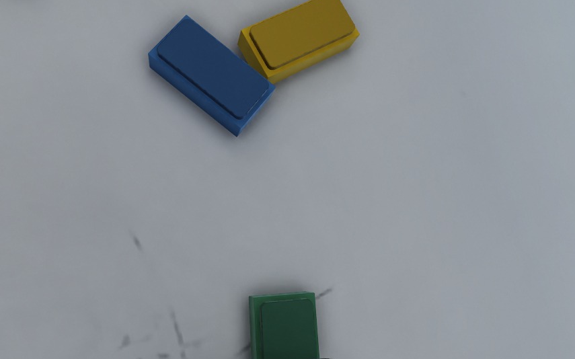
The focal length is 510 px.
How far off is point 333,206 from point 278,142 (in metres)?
0.049

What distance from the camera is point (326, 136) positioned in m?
0.303

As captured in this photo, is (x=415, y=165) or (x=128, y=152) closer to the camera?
(x=128, y=152)

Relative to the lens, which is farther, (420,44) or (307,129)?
(420,44)

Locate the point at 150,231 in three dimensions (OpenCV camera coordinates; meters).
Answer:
(-0.072, 0.027, 0.273)

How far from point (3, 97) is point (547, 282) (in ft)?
1.083

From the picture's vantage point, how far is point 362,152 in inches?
12.05

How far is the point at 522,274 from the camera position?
0.314 meters

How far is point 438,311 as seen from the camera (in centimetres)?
29.9

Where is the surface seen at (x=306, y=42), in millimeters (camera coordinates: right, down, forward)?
(11, -77, 285)

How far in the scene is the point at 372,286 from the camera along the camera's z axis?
0.293 m

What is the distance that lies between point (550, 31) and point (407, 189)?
16.2 cm

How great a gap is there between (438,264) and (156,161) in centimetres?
17.3

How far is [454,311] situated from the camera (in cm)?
30.1

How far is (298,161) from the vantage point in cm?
29.7

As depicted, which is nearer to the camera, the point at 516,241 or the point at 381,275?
the point at 381,275

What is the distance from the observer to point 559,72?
0.347 metres
